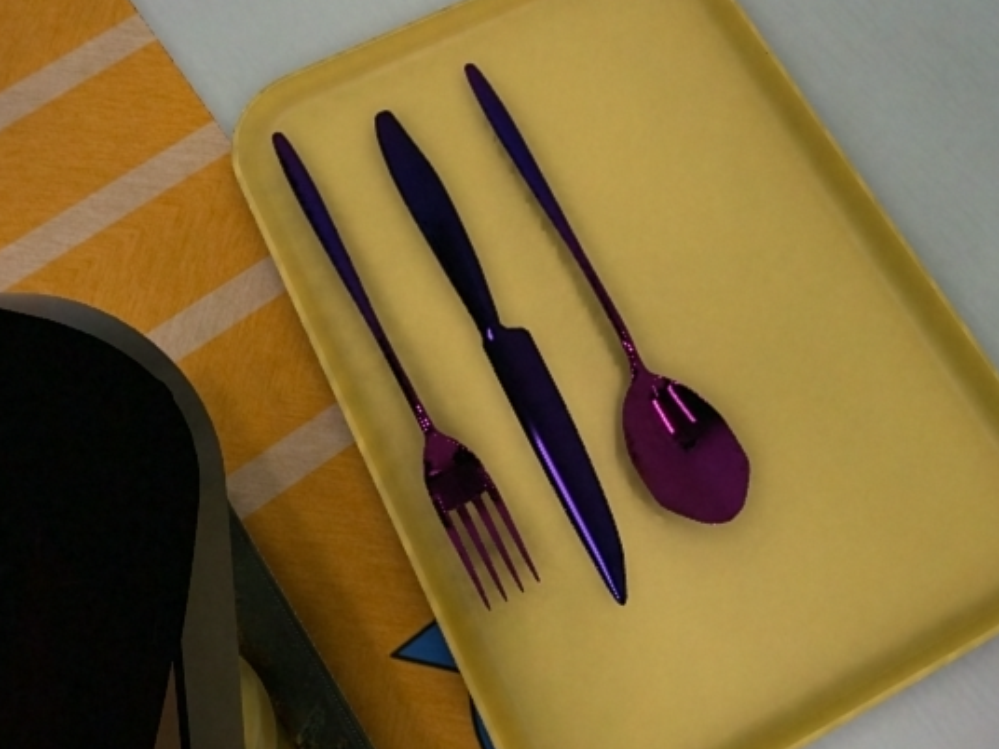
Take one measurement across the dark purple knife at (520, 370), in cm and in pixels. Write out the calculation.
Actual size ~ 20.7 cm
Edges: (384, 110), (626, 573)
Size in the image = sqrt((626 - 384)**2 + (573 - 110)**2) = 522 px
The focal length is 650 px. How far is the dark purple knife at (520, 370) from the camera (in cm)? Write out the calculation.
Depth = focal length * actual size / size in the image = 650 * 20.7 / 522 = 25.8 cm
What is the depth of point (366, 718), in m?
0.228
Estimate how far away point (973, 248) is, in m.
0.266
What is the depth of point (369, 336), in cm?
25.6
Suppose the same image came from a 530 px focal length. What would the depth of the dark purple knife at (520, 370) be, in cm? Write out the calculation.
Depth = focal length * actual size / size in the image = 530 * 20.7 / 522 = 21.0 cm
